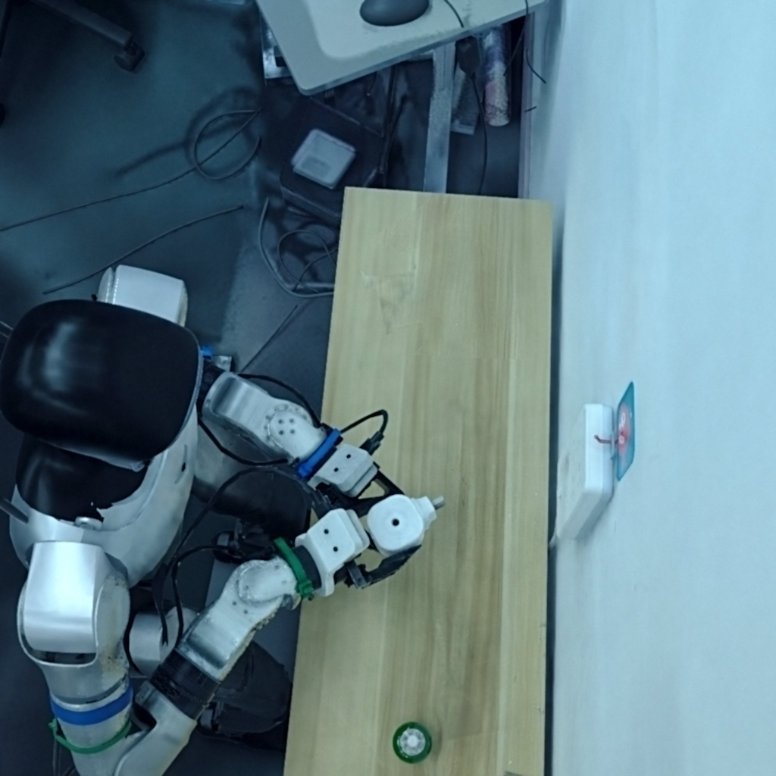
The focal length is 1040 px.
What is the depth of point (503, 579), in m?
1.269
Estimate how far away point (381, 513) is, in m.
1.103
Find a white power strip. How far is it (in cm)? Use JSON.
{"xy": [589, 499], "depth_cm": 96.0}
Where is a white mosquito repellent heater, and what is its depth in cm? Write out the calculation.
Location: (412, 512)
Edges: (369, 534), (445, 504)
Size in pixels = sqrt((445 - 369)**2 + (534 - 504)**2) = 82 px
Physical size ~ 9.2 cm
Distance from the camera = focal length * physical size / size in pixels = 1040 * 9.2 / 82 = 116.7 cm
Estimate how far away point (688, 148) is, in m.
0.753
